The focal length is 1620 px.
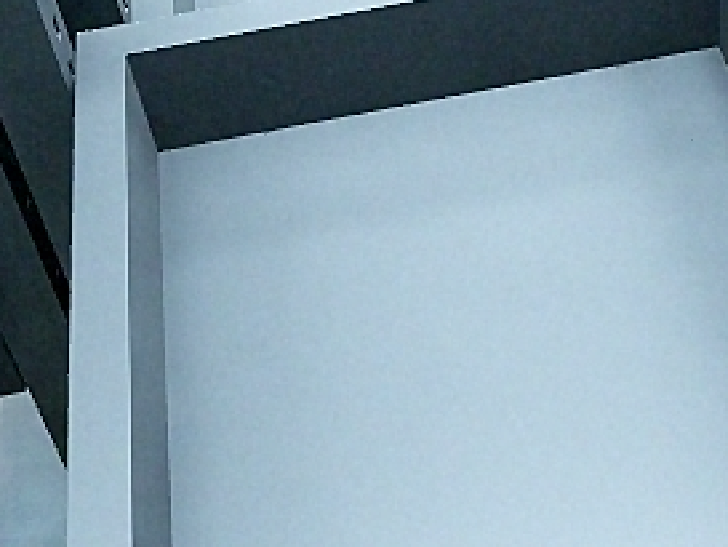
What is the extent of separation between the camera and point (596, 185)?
29.87 inches

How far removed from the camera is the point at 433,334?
71.0 cm

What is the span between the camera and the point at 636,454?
0.649m

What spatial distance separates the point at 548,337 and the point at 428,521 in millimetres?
105

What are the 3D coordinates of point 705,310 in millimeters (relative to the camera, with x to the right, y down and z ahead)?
(148, 16, 695)

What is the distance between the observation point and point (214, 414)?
698 millimetres

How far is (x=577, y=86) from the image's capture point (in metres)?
0.810

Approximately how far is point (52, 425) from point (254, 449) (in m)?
0.276

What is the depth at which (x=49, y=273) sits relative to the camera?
84.8 cm

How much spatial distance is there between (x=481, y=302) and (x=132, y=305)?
0.155 metres

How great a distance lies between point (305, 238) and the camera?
2.507ft

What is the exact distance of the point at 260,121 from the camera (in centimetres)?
81.7

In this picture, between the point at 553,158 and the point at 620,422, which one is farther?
the point at 553,158

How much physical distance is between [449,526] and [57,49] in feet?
0.964

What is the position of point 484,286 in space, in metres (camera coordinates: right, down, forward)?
(0.054, 0.006, 0.725)

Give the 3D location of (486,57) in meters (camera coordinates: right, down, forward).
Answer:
(0.061, -0.108, 0.803)

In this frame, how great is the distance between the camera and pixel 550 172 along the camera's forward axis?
2.526 ft

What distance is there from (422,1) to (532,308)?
166mm

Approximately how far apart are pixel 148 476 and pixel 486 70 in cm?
29.2
